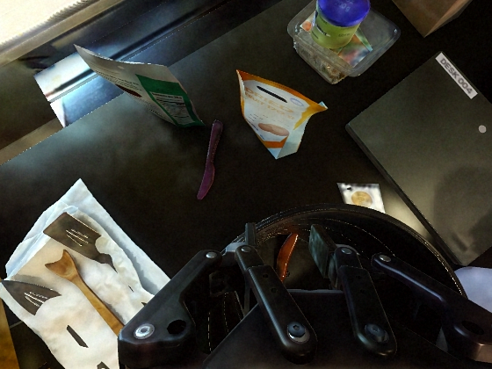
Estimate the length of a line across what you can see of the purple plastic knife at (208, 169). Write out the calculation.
Real span ≈ 17.4 cm
Edge pixels: (202, 198), (219, 121)
Apparent span = sqrt((219 - 202)^2 + (198 - 121)^2) = 79 px
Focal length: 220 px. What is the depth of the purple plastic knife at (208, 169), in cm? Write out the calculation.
Distance = focal length * real span / apparent span = 220 * 17.4 / 79 = 48.5 cm
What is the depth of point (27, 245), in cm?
45.7
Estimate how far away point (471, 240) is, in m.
0.464
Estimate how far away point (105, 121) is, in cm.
49.7
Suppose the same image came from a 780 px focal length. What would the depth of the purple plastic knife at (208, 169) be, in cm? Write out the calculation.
Distance = focal length * real span / apparent span = 780 * 17.4 / 79 = 171.8 cm
